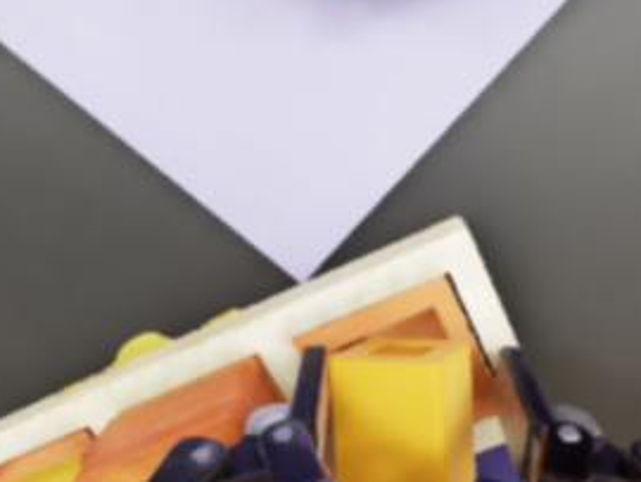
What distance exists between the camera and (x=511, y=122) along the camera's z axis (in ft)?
0.569

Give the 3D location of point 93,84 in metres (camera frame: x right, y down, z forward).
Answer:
(-0.067, -0.046, 0.179)

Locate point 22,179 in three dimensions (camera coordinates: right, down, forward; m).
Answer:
(-0.095, -0.019, 0.193)

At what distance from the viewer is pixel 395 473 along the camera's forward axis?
0.152m

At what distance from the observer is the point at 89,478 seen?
16.2 centimetres

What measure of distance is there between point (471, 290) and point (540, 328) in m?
0.040

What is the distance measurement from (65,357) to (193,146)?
0.309 feet

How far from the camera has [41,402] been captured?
213 millimetres

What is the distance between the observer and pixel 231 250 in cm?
19.4

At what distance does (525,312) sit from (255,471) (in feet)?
0.360

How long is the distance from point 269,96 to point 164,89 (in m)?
0.031

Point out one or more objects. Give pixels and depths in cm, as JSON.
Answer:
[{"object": "orange-red block", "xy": [245, 373], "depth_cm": 17.9}]

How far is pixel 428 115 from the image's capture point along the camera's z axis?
0.566ft

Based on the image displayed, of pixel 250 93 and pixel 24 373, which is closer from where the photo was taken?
pixel 250 93

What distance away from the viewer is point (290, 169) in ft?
0.595

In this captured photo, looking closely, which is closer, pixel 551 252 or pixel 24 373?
pixel 551 252

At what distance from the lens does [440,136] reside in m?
0.177
